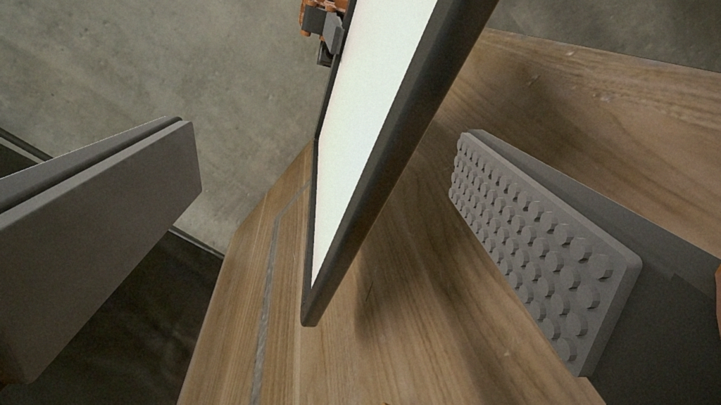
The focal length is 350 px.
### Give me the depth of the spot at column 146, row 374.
60.2 cm or so.

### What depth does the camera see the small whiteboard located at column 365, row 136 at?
The camera is 17.9 cm from the small whiteboard located at column 365, row 136.

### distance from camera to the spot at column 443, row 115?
Around 41.9 cm.

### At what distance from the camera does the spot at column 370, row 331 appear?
Close to 30.7 cm.

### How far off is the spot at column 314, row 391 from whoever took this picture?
Maybe 32.2 cm.

